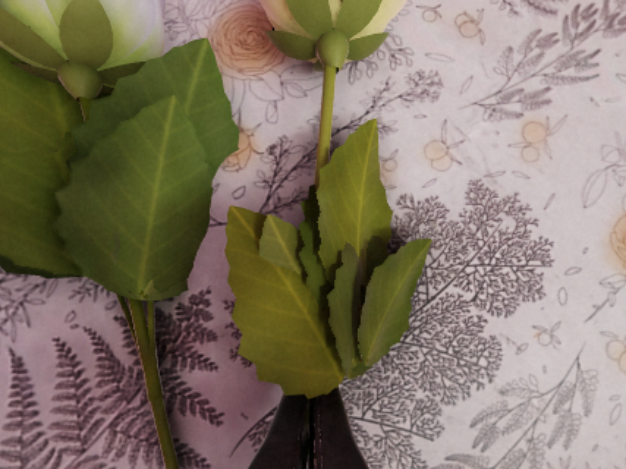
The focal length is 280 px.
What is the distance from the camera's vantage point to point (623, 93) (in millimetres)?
123

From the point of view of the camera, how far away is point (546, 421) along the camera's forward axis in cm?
10.7

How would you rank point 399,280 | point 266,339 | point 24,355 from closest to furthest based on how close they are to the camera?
point 266,339
point 399,280
point 24,355

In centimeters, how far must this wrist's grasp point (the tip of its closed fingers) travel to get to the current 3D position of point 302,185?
7.7

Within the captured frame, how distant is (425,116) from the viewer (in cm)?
12.6

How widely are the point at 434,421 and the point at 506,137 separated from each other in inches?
5.08

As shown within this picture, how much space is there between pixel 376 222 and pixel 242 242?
0.190ft

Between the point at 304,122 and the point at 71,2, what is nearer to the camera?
the point at 71,2

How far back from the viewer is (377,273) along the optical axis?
3.53 inches

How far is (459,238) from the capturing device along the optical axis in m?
0.118

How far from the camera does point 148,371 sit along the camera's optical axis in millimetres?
109

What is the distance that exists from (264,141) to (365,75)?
0.190 feet

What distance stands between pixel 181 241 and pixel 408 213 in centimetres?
9.9

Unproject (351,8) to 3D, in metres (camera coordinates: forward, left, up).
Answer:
(0.091, -0.013, 0.075)

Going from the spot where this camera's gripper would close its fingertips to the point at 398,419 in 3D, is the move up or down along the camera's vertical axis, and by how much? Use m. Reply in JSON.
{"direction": "down", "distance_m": 0.026}

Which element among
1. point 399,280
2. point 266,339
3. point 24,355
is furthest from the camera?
point 24,355

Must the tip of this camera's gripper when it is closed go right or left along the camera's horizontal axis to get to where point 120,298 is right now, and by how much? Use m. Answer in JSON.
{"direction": "left", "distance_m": 0.077}

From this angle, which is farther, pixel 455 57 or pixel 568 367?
pixel 455 57

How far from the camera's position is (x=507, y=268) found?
0.115 m

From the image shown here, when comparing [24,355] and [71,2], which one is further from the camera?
[24,355]

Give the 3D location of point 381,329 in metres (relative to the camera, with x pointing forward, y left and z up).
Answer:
(0.095, -0.025, -0.033)

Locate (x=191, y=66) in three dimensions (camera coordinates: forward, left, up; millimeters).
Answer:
(111, 47, 66)

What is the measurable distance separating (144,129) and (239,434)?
12.5 centimetres

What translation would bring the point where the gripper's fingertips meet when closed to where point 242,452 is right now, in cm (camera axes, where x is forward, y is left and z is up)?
(1.5, 2.8, -3.8)

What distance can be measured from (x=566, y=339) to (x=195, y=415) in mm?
157

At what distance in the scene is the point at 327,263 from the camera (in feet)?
0.281

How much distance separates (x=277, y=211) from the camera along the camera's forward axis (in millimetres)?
124
